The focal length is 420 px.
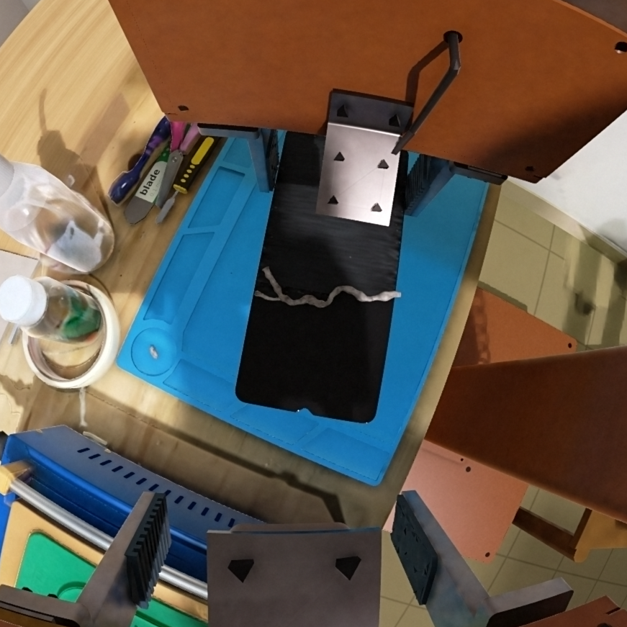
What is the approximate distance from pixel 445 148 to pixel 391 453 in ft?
0.873

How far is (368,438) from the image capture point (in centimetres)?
34.1

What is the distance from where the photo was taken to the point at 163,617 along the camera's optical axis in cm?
19.8

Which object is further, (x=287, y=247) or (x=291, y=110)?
(x=287, y=247)

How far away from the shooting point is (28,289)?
23.9cm

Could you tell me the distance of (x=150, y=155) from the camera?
36.6 cm

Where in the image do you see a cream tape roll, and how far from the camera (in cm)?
[59, 381], 32.0 cm

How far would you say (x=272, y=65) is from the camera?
11.3cm

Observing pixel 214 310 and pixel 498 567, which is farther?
pixel 498 567

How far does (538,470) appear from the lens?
329 mm

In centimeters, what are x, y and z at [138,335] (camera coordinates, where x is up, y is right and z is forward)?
(-2.0, -15.6, 34.8)

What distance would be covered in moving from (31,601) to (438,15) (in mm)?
175

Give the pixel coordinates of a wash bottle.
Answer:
(46, 207)

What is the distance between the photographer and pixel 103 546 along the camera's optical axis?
206 mm

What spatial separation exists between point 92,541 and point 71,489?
0.047 metres

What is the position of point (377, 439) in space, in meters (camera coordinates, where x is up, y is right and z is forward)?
(-0.107, 0.056, 0.341)

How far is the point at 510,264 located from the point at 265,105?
1.206 meters

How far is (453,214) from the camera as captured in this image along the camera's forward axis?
38.1cm

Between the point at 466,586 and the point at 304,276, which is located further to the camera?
the point at 304,276
